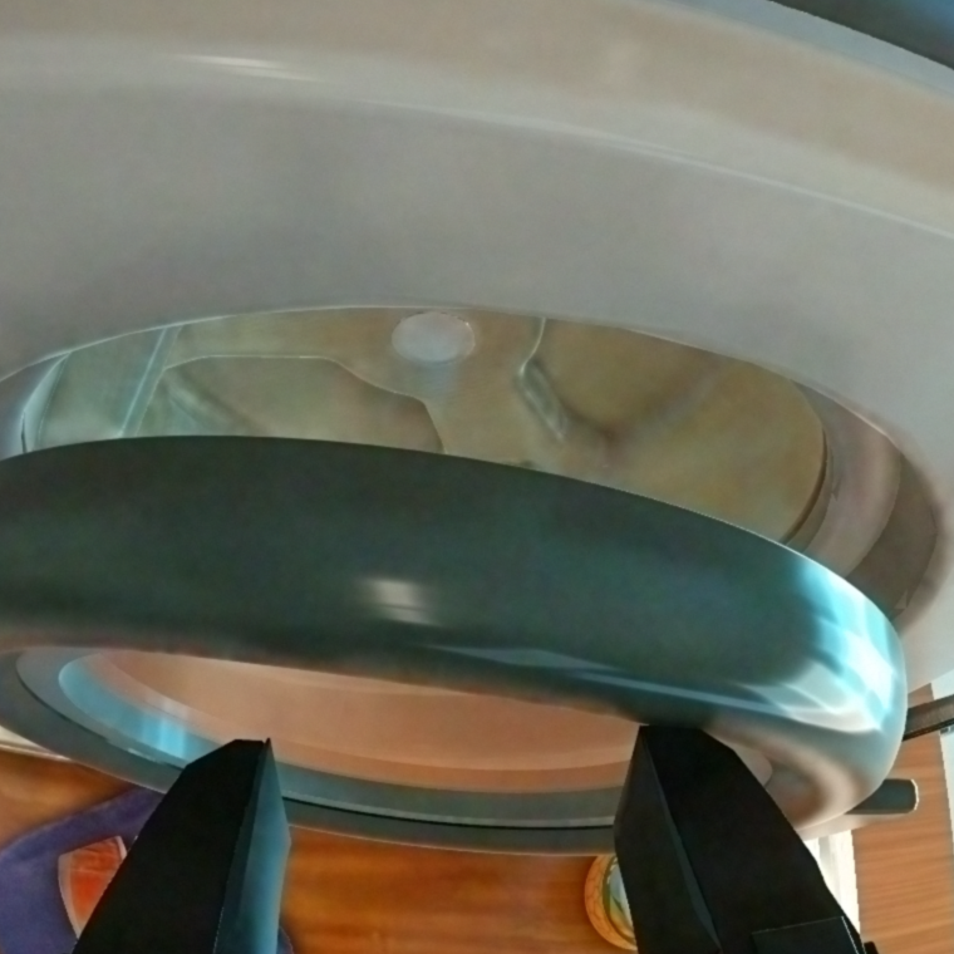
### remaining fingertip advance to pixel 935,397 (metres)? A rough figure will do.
Still 0.02 m.

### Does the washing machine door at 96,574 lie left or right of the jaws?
Left, judging by the image.

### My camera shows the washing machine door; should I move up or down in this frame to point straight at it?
Looks like up.

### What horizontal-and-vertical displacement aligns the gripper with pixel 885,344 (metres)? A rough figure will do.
0.06 m to the right and 0.06 m up, then it's aligned.

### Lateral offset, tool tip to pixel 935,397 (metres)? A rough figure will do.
It's 0.07 m to the right.

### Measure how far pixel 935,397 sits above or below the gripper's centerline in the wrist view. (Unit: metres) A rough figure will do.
Move 0.05 m up.

